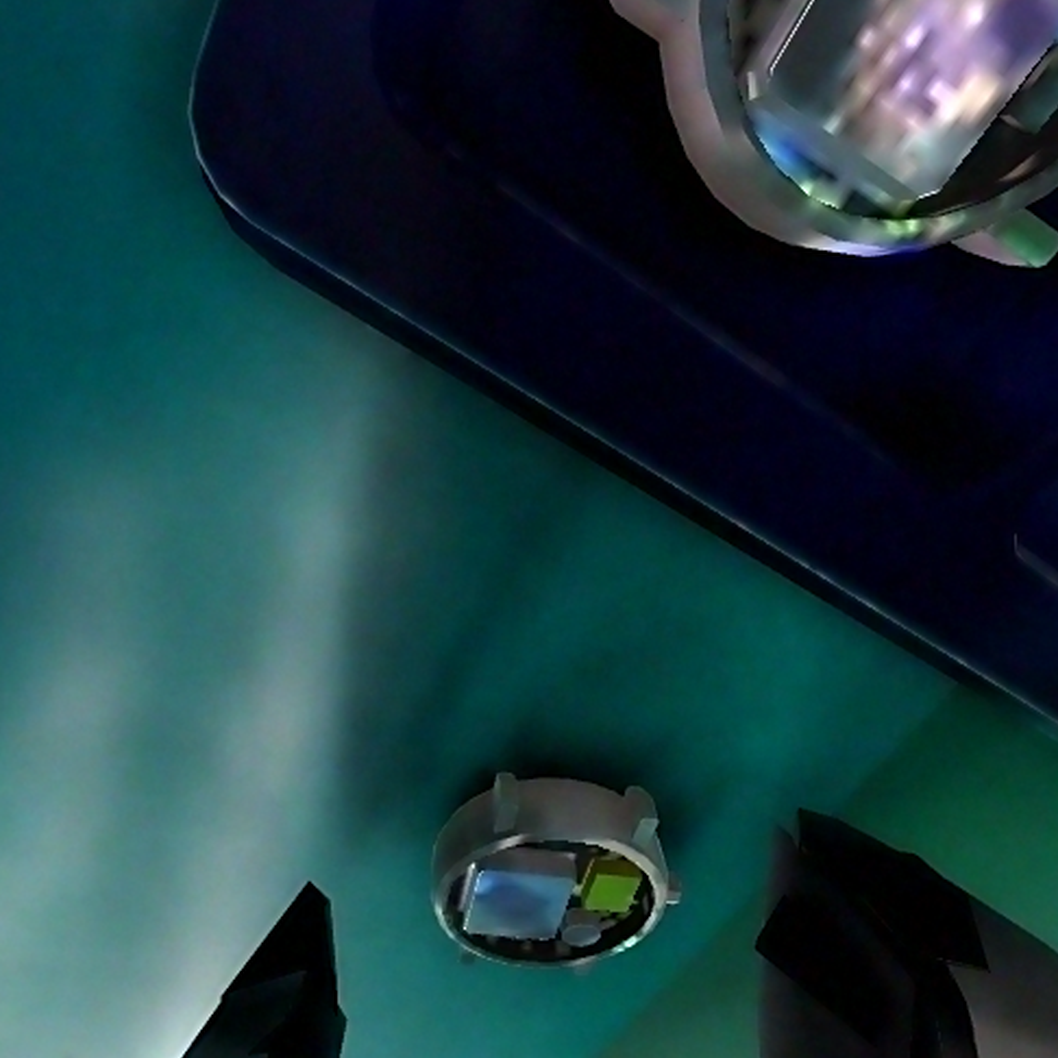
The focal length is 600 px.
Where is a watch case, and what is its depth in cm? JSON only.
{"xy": [593, 876], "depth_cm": 9.1}
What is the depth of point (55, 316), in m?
0.06
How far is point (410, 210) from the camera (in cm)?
4.3
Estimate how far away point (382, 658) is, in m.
0.08
